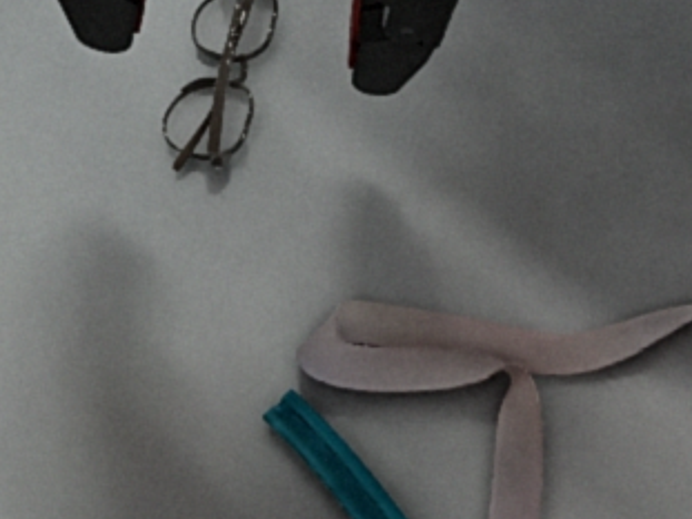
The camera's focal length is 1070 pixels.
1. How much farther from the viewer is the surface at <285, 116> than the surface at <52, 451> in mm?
84
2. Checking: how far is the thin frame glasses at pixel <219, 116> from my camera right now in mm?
609
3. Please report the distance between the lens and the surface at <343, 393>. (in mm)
547
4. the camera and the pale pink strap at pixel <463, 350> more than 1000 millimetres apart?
No.
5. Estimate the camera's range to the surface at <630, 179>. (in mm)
586
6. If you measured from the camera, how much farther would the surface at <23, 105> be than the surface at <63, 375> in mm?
92
